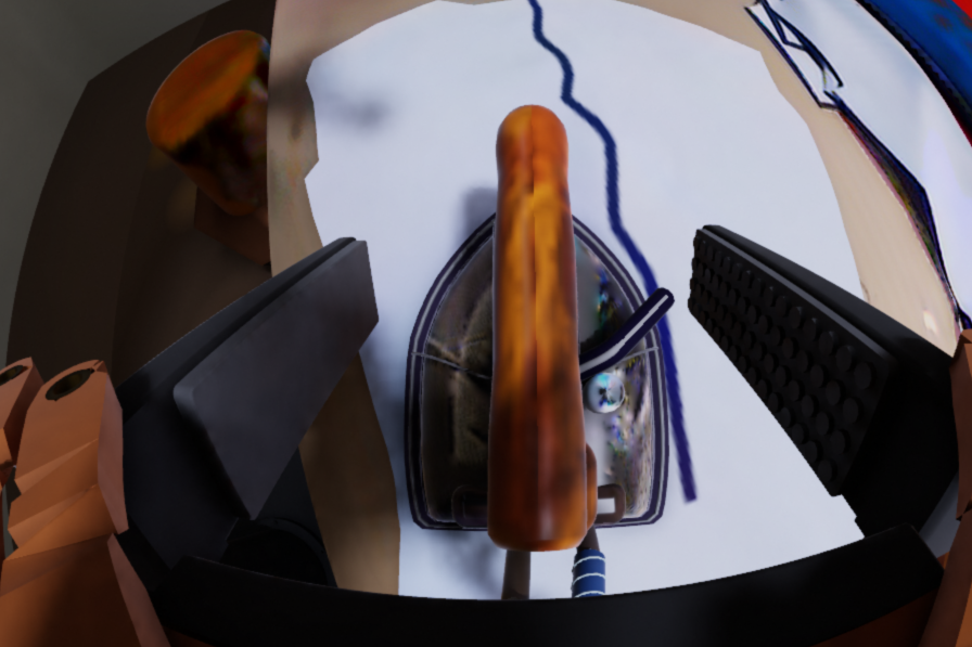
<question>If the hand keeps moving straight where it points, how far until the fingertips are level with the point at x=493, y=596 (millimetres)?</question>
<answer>Roughly 31 millimetres.</answer>
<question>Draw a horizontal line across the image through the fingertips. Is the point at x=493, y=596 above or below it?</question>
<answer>Below.</answer>
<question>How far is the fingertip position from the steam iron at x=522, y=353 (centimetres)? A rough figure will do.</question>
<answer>Roughly 4 centimetres.</answer>
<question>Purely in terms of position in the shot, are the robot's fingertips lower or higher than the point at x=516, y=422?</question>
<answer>Higher.</answer>
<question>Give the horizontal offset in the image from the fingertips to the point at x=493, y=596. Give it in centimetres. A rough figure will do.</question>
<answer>Left: 2 centimetres.</answer>
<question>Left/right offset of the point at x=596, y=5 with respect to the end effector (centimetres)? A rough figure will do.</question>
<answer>Right: 7 centimetres.</answer>
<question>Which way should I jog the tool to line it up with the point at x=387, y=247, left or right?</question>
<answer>Left.</answer>
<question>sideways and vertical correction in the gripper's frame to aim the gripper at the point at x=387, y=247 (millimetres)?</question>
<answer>Left: 90 millimetres, down: 40 millimetres.</answer>
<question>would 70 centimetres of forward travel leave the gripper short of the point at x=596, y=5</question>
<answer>No.</answer>
